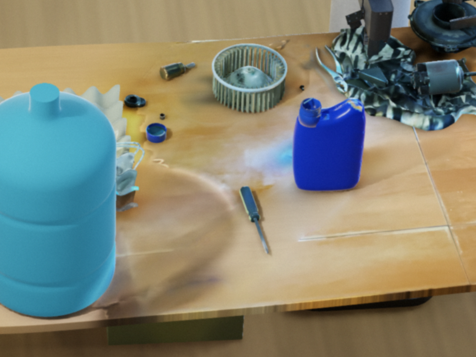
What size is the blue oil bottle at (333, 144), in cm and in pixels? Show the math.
Actual size ≈ 13.7 cm
Opposite edges: (292, 144), (364, 144)
Size in the image = 364 - 292 = 72 px
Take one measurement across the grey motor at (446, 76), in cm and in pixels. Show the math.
Actual size ≈ 6.5 cm
Opposite edges: (445, 60), (448, 92)
Size in the image = sqrt((448 - 445)^2 + (92 - 60)^2) = 32 px
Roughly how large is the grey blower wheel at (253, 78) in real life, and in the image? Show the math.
Actual size ≈ 14.7 cm
Opposite edges: (212, 78), (285, 78)
Size in the image = 285 - 212 = 73 px
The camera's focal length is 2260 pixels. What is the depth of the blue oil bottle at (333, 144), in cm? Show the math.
Distance from the camera = focal length * actual size / size in the image = 2260 * 13.7 / 72 = 430.0 cm
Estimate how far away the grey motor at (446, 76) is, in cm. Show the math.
Distance from the camera = focal length * actual size / size in the image = 2260 * 6.5 / 32 = 459.1 cm
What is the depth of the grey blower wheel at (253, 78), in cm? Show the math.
Distance from the camera = focal length * actual size / size in the image = 2260 * 14.7 / 73 = 455.1 cm
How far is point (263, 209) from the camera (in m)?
4.338
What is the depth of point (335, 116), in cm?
426.9
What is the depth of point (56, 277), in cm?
402.7
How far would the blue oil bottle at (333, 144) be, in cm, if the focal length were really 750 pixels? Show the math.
Distance from the camera = focal length * actual size / size in the image = 750 * 13.7 / 72 = 142.7 cm
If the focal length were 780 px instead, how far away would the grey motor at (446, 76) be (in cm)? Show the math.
Distance from the camera = focal length * actual size / size in the image = 780 * 6.5 / 32 = 158.4 cm
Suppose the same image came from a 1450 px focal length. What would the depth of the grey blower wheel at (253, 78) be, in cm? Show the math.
Distance from the camera = focal length * actual size / size in the image = 1450 * 14.7 / 73 = 292.0 cm
